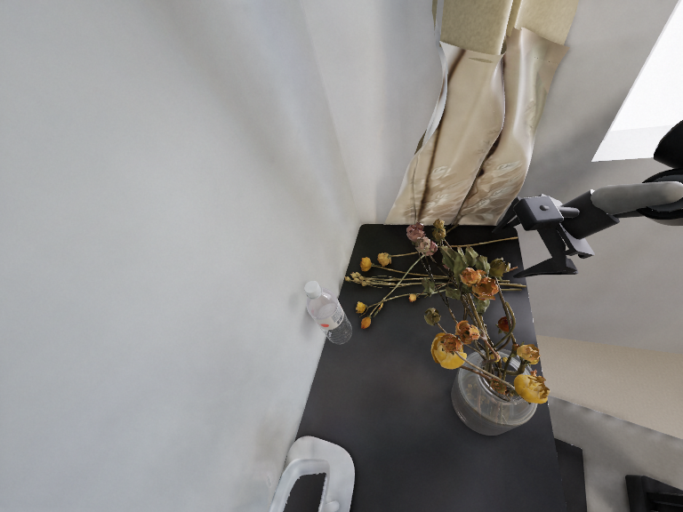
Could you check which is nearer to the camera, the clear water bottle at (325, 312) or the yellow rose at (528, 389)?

the yellow rose

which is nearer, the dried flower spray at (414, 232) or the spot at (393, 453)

the dried flower spray at (414, 232)

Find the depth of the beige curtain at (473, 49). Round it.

35 cm

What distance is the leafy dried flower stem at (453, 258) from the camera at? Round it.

24 cm

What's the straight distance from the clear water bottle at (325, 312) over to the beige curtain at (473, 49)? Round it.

47 cm

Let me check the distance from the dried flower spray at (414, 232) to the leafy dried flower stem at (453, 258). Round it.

5 cm

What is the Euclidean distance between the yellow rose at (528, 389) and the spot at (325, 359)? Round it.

42 cm

